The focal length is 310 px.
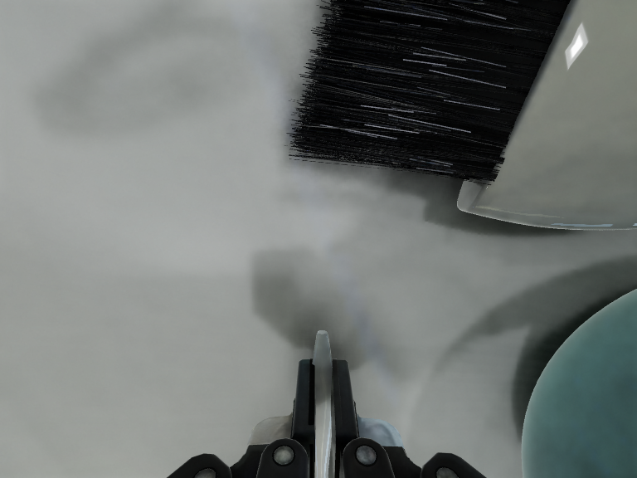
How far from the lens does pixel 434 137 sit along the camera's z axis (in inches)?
3.68

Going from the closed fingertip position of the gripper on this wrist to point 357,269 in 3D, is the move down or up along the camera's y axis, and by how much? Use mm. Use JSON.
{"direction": "up", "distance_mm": 44}

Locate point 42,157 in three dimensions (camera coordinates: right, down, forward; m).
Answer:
(-0.106, -0.031, 0.117)

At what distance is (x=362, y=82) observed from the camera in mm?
94

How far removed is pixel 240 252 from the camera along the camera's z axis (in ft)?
0.411

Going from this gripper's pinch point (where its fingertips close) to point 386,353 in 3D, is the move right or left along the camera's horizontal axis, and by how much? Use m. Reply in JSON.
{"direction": "right", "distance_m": 0.029}

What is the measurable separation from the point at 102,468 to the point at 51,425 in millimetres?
32

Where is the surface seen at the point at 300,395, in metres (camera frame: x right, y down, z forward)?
(-0.006, 0.051, 0.100)

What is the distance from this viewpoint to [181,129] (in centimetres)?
11.4

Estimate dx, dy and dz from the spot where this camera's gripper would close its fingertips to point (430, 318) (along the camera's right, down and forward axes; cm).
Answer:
(4.6, -2.3, 0.8)

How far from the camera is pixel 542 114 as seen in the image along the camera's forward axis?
85mm

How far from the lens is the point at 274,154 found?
0.381ft

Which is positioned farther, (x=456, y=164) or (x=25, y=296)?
(x=25, y=296)

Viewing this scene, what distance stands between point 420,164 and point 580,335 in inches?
3.43

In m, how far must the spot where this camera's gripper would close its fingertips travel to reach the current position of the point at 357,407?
0.033

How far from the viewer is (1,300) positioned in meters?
0.131

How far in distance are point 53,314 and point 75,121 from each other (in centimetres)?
8.2

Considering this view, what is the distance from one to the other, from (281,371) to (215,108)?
0.113 metres

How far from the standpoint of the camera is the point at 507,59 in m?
0.086

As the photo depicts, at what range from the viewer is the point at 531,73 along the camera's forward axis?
8.5 cm

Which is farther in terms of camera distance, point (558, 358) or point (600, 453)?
point (558, 358)

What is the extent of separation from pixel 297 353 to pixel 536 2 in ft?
0.470

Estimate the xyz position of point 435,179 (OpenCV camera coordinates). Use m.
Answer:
(0.045, -0.023, 0.118)

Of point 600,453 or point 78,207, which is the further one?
point 78,207

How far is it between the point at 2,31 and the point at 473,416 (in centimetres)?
24.2
